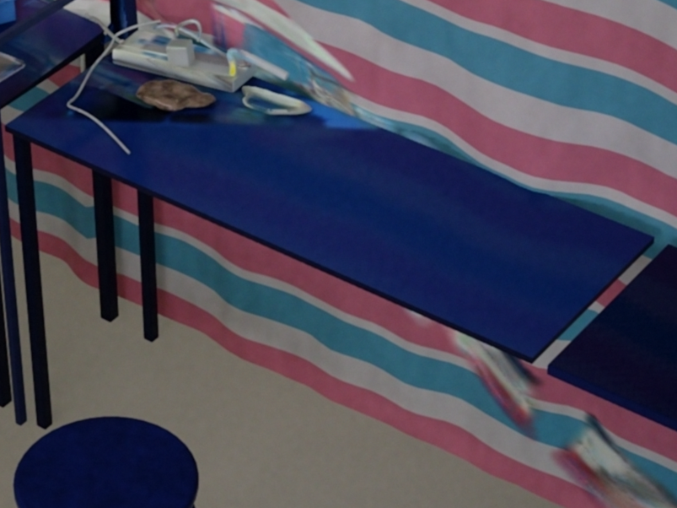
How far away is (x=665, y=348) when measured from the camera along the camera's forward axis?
3868 millimetres

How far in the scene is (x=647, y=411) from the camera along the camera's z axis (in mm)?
3749

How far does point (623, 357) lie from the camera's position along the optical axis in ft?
12.622

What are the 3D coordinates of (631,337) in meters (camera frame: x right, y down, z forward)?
(0.484, 0.139, 3.888)

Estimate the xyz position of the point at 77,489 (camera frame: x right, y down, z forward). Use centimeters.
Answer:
(-44.6, 40.1, 398.5)

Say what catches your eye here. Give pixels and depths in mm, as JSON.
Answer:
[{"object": "white power strip", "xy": [238, 68], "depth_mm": 4472}]

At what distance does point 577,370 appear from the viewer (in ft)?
12.532

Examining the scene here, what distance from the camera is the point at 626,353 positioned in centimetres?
385.6

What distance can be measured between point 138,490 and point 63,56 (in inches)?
39.24

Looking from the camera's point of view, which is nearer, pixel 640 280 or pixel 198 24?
pixel 640 280

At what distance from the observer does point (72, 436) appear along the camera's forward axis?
4091mm

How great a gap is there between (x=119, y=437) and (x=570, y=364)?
32.21 inches

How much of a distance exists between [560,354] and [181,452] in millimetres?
695

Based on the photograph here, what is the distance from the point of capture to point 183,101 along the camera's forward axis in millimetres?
4400

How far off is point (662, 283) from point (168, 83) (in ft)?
3.450

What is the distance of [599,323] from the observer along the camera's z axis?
391.7 centimetres
